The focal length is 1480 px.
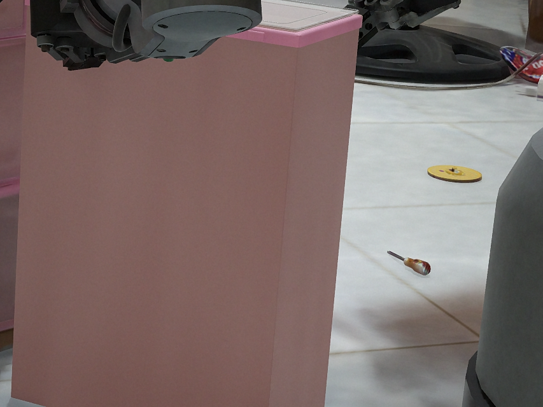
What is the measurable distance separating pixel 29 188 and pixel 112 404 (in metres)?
0.163

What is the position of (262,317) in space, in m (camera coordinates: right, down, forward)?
(-0.006, 0.075, 0.985)

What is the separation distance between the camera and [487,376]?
2.895ft

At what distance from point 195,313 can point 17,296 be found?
0.142 meters

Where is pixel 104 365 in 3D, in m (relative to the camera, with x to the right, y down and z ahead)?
(-0.117, 0.114, 1.045)

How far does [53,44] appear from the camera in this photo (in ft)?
2.881

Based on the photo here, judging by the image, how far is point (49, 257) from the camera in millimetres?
1044

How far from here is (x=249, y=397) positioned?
3.290ft

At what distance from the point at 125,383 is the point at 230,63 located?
0.245 metres

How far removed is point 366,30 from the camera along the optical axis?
1.070 m

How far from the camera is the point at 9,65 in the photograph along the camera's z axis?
113.4 cm

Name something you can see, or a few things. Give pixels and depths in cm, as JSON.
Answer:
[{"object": "yellow round disc", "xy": [434, 172], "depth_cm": 181.1}, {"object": "small screwdriver", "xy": [419, 266], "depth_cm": 143.2}]

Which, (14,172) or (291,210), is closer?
(291,210)

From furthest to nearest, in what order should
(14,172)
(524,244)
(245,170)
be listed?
1. (14,172)
2. (245,170)
3. (524,244)

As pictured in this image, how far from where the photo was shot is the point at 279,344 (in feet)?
3.272

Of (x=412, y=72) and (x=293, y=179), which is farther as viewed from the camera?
(x=412, y=72)

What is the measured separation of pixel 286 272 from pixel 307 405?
0.441 feet

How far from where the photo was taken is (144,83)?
0.983 metres
